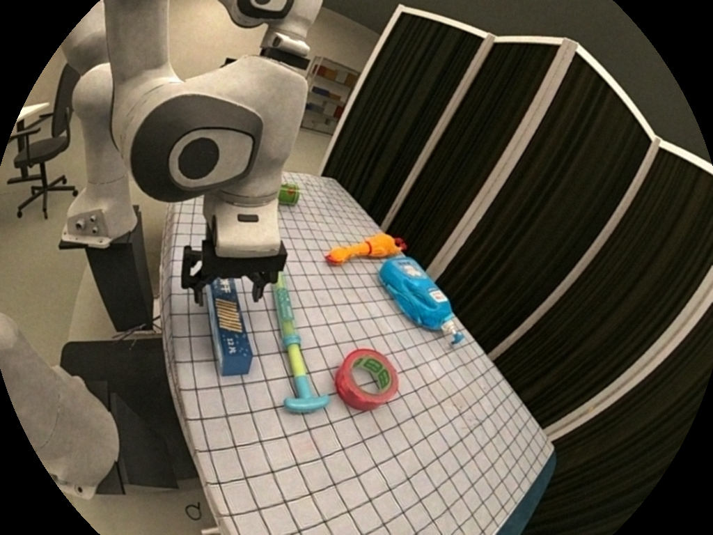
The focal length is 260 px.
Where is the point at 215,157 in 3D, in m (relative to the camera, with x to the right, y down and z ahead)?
(-0.102, -0.079, 0.154)

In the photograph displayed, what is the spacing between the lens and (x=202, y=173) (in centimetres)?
15.4

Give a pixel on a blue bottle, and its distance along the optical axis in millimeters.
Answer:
(413, 301), 608 millimeters

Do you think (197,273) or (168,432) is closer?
(197,273)

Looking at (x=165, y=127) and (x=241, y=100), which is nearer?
(x=165, y=127)

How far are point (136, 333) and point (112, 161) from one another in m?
0.92

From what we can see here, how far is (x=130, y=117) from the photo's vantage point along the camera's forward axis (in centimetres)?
11.1

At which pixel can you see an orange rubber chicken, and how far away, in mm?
(382, 243), 766 mm

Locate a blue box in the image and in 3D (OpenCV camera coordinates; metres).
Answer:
(229, 313), at (-0.207, 0.074, 0.376)

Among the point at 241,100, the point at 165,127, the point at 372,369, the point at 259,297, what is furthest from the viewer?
the point at 372,369

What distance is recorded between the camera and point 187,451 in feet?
1.81

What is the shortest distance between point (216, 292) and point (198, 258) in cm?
12.1

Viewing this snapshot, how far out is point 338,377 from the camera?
1.348ft

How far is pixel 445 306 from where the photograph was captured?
0.62 m

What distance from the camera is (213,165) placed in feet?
0.51

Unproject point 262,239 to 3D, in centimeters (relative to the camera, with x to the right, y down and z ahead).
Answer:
(-8.9, -2.6, 22.8)

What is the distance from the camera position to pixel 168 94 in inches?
4.33

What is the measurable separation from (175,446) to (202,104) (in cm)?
94.7

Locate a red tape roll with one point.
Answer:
(364, 355)

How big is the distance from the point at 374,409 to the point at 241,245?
35.6 centimetres

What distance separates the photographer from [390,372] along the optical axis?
1.422 ft
